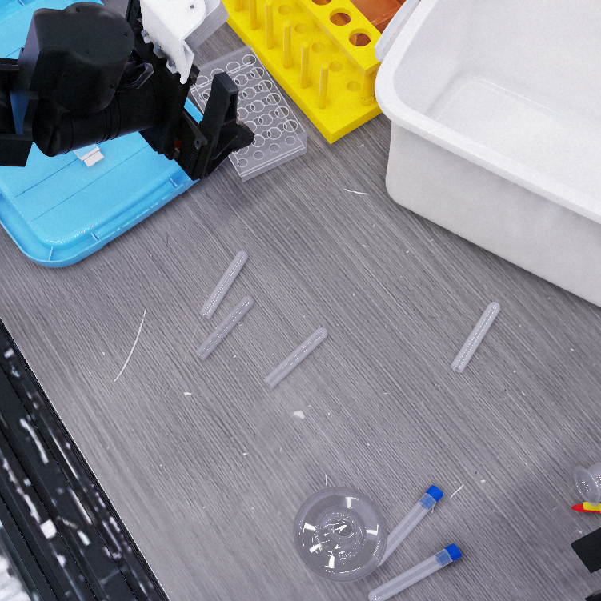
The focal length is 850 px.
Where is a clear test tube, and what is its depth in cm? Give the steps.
Position in the image: (380, 594)
Edge pixels: (369, 600), (449, 554)
Apparent span = √((449 − 369)² + (600 − 554)²) = 92 px
Actual span ≈ 7.9 cm
Distance from the camera = focal length × actual span ÷ apparent span = 850 × 7.9 ÷ 92 = 73.0 cm
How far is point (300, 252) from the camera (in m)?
0.852
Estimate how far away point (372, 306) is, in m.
0.823
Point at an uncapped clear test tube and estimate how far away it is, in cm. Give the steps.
Position in the image: (486, 322)
Edge pixels: (455, 370), (496, 302)
Apparent span = √((496 − 455)² + (370 − 302)²) = 79 px
Actual span ≈ 7.6 cm
Distance from the camera = focal length × actual span ÷ apparent span = 850 × 7.6 ÷ 79 = 81.8 cm
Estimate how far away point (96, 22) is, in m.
0.616
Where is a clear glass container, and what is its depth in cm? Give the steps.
Position in the image: (334, 520)
Edge pixels: (340, 486), (340, 582)
Apparent span = 582 − 486 = 96 px
Actual span ≈ 7.6 cm
Distance from the camera = focal length × actual span ÷ apparent span = 850 × 7.6 ÷ 96 = 67.3 cm
